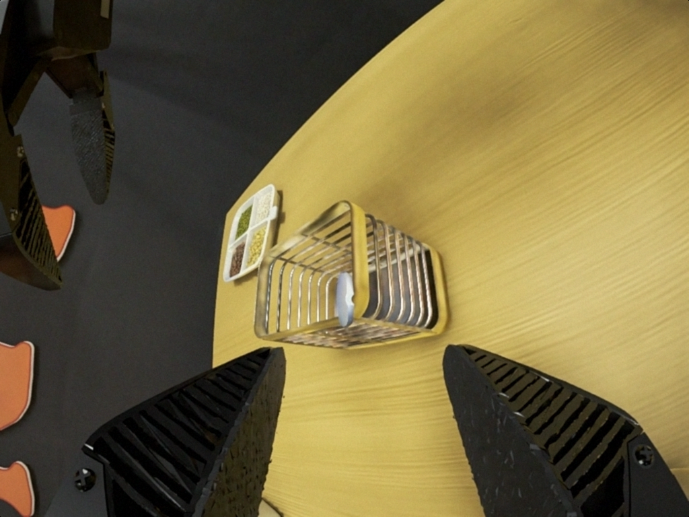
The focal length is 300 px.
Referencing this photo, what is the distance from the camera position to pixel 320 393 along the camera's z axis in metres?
0.289

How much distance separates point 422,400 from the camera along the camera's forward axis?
8.06 inches

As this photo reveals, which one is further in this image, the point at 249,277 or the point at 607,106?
the point at 249,277

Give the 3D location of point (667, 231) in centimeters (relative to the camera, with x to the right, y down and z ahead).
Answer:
(19.6, -1.7, 10.2)

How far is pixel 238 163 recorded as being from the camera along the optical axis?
0.976 m

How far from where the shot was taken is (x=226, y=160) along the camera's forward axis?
3.080 ft

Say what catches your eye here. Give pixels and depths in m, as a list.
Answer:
- metal wire utensil holder (412,312): 0.176 m
- silver spoon (344,314): 0.091 m
- white divided tray (261,224): 0.471 m

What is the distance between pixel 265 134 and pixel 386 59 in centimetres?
74.4

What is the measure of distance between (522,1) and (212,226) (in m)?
0.860

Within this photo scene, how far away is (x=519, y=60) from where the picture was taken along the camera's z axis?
0.687ft

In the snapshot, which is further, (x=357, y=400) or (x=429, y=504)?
(x=357, y=400)

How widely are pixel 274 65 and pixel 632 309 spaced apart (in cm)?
108.3

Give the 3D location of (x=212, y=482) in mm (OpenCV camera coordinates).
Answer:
(-19, 31, 30)

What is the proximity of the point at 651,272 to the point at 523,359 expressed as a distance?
10.1cm

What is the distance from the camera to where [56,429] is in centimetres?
30.1

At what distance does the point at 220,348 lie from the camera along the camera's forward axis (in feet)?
1.725

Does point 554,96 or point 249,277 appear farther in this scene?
point 249,277

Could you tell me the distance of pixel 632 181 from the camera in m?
0.124
